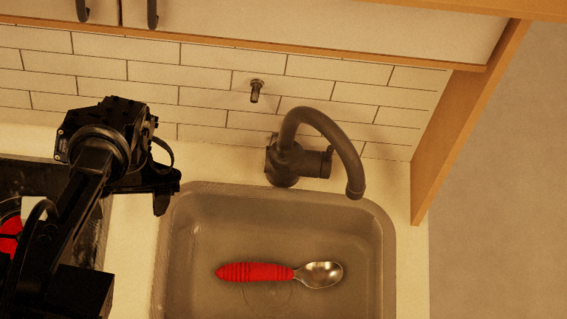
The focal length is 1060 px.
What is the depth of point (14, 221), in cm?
106.0
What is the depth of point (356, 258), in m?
1.159
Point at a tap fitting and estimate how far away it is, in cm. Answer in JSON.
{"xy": [327, 163], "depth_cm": 109.0}
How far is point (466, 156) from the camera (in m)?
1.773
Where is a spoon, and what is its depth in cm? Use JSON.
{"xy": [252, 272], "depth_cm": 111.9}
